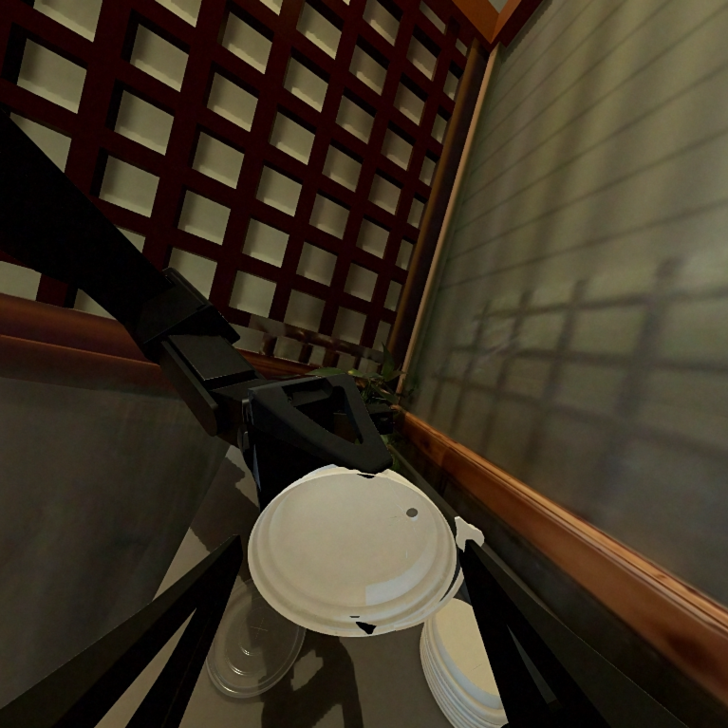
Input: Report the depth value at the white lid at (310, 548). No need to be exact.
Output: about 11 cm
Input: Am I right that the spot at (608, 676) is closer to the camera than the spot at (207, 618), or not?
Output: yes
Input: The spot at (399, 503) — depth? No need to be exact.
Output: about 11 cm
